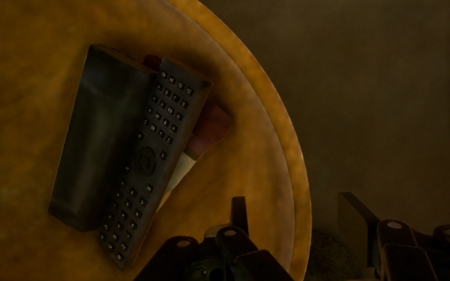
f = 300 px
How far do I need to slide sideways to line up with the remote at [138, 205]?
1. left by 109 millimetres
2. right by 109 millimetres

1

What depth does the camera see the black rectangular box at [117, 81] at?
1. 216 millimetres
2. 364 millimetres
3. 613 millimetres

1

Please give the horizontal and the vertical move that line up the jaws with the point at [344, 79].
1. right by 66 millimetres and down by 69 millimetres
2. left by 66 millimetres and up by 69 millimetres
3. left by 66 millimetres and down by 69 millimetres
4. right by 66 millimetres and up by 69 millimetres

4

Break down the path from the hand to the point at [201, 229] into its three gripper-frame parts.
1. left by 62 millimetres, up by 69 millimetres and forward by 101 millimetres
2. right by 62 millimetres, up by 69 millimetres and forward by 101 millimetres
3. left by 62 millimetres, down by 69 millimetres and forward by 101 millimetres
4. right by 62 millimetres, down by 69 millimetres and forward by 101 millimetres

3

Would moving the gripper 200 millimetres in its pointing direction leave it still before the remote at [138, 205]?
1. Yes
2. No

2

Let me know the depth of the point at [344, 79].
1. 908 millimetres
2. 268 millimetres
3. 493 millimetres

2

Given the gripper's current pointing direction, how far ahead of the fingertips is the point at [77, 229]?
1. 52 millimetres
2. 81 millimetres

2

Tell me the horizontal and vertical moves to align the end effector with the black rectangular box at [117, 81].
1. right by 116 millimetres and down by 69 millimetres
2. right by 116 millimetres and up by 69 millimetres
3. left by 116 millimetres and down by 69 millimetres
4. left by 116 millimetres and up by 69 millimetres

4

